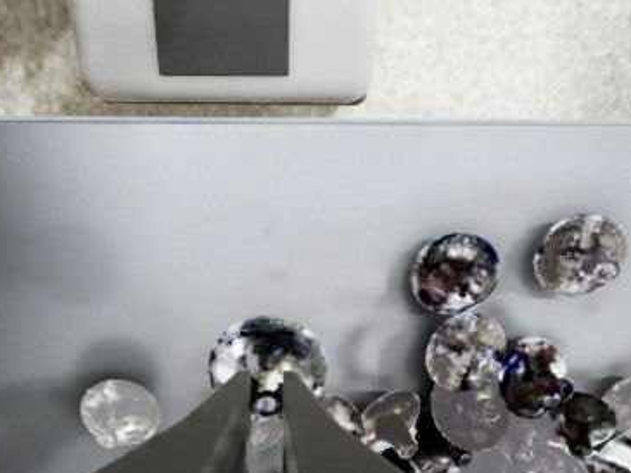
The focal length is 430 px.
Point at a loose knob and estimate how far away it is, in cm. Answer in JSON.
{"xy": [471, 271], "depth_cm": 13.8}
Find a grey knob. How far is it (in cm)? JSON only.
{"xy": [550, 468], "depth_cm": 15.9}
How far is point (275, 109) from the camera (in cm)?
85.8
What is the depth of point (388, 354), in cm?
16.4
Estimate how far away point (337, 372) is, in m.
0.167
